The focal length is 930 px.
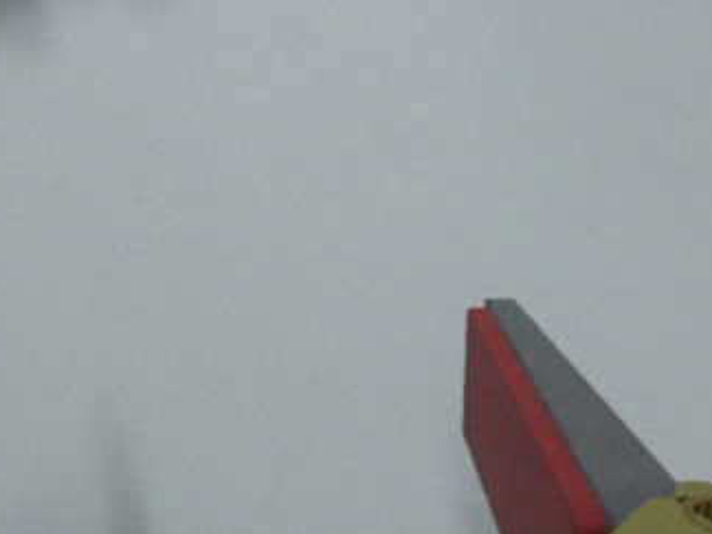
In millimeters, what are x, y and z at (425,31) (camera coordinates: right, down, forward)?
(18, -60, 234)

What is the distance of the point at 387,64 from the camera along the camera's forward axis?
23.5 cm

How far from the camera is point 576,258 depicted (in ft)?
0.827

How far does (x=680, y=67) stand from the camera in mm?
244

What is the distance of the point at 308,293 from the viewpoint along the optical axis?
246 mm

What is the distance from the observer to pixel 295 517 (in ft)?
0.850

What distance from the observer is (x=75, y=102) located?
228mm

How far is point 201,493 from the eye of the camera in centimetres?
25.5

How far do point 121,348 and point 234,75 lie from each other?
77mm

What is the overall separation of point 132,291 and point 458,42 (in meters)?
0.106

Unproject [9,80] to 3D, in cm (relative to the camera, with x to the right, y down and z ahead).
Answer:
(-8.8, -4.7, 22.5)

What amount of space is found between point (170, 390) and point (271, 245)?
0.047m

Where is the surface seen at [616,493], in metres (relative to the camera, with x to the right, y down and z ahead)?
(0.026, 0.022, 0.098)

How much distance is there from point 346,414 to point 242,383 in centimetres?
2.9

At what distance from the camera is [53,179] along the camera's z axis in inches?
9.11

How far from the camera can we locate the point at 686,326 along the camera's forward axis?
0.260m
